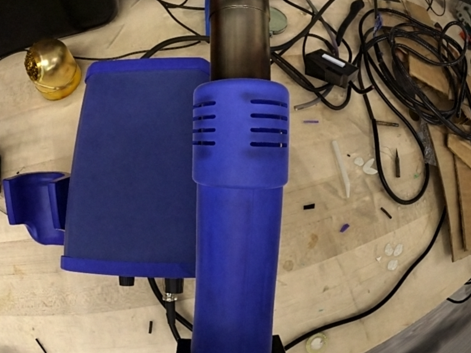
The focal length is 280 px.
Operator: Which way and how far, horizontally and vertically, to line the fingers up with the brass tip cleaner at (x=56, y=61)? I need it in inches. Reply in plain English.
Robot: The end effector points straight at the brass tip cleaner at (x=56, y=61) after shifting 7.5 inches to the left and 8.4 inches up.
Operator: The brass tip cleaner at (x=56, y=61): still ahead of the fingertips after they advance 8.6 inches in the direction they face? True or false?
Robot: false
